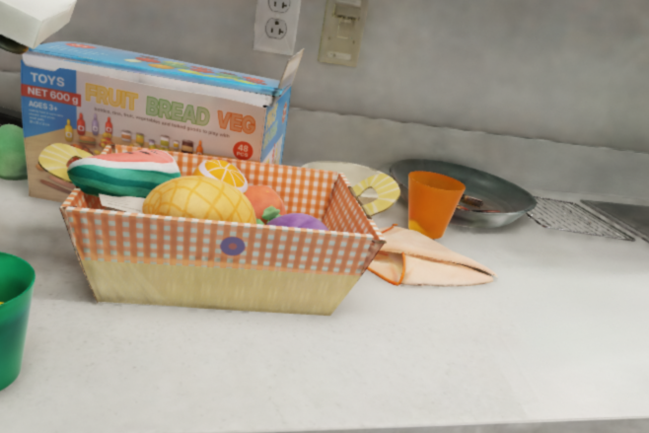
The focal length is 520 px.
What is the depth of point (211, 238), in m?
0.436
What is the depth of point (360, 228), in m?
0.508
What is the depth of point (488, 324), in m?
0.557
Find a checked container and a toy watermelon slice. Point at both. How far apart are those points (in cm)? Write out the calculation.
Checked container: at (309, 276), depth ≈ 47.4 cm
Toy watermelon slice: at (102, 177), depth ≈ 44.3 cm
Offset across the image ≈ 19.6 cm
Depth offset = 47.4 − 44.3 = 3.1 cm
Distance = √(offset across the image² + depth offset²) = √(19.6² + 3.1²) = 19.8 cm
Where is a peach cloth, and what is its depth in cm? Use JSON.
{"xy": [406, 254], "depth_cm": 63.5}
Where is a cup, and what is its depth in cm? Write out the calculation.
Pixel: (440, 201)
Edges: (408, 194), (453, 213)
Apparent size = √((453 − 408)² + (213 − 194)²) = 49 px
Actual size ≈ 6.7 cm
Depth = focal length × actual size / apparent size = 520 × 6.7 / 49 = 71.1 cm
